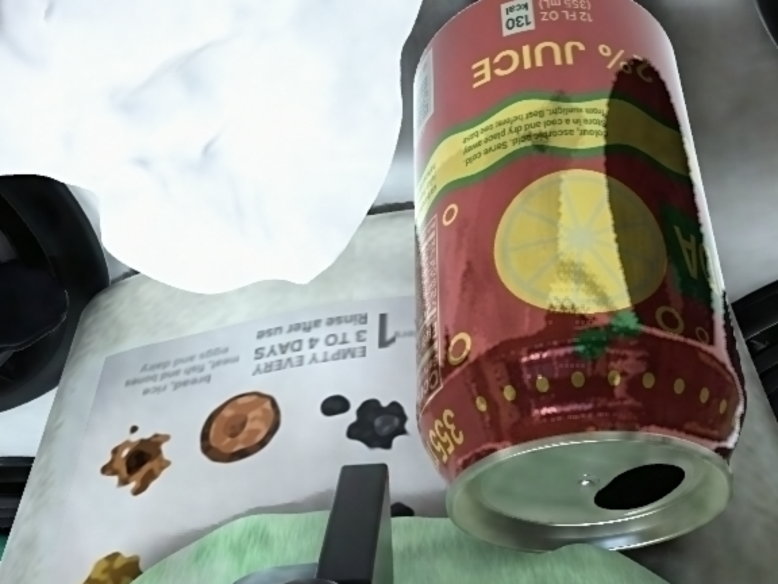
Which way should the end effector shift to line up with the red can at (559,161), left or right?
left
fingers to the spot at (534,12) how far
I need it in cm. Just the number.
10.9
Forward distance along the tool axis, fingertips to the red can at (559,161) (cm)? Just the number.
4.5
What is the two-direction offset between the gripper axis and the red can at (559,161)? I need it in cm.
left: 1.1 and up: 4.6
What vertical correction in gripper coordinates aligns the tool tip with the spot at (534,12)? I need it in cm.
up: 7.4
